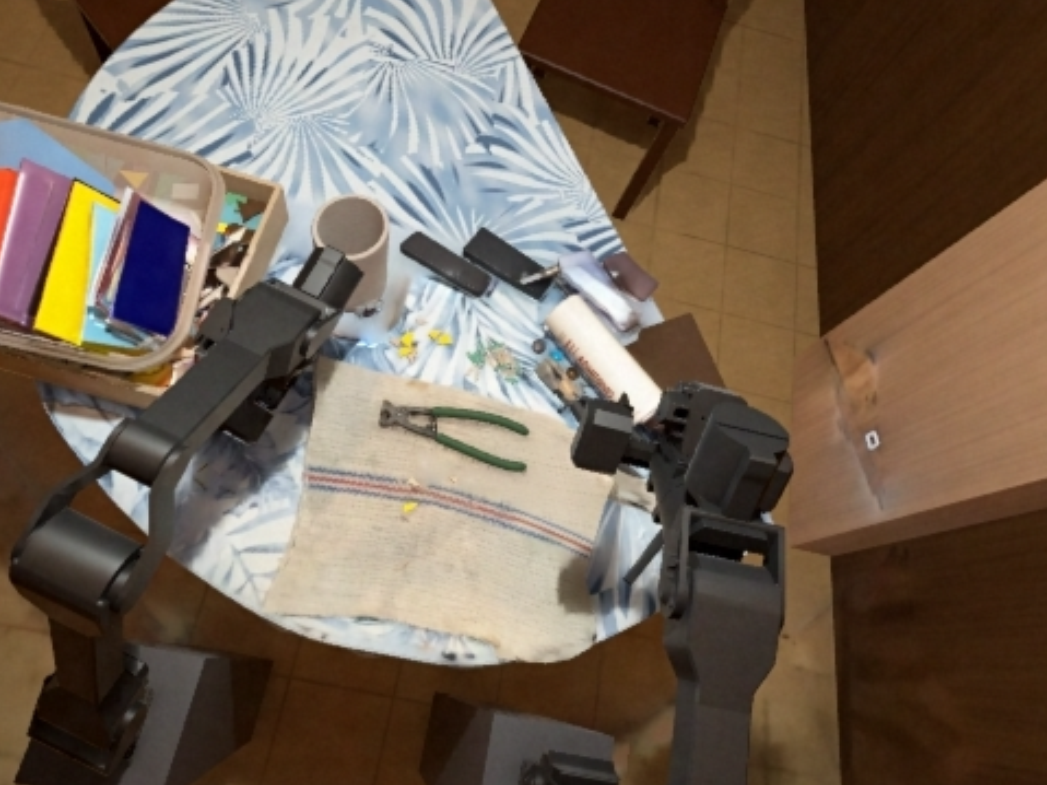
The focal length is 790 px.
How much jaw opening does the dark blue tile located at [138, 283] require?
About 6.5 centimetres
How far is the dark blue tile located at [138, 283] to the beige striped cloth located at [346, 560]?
About 38.3 centimetres
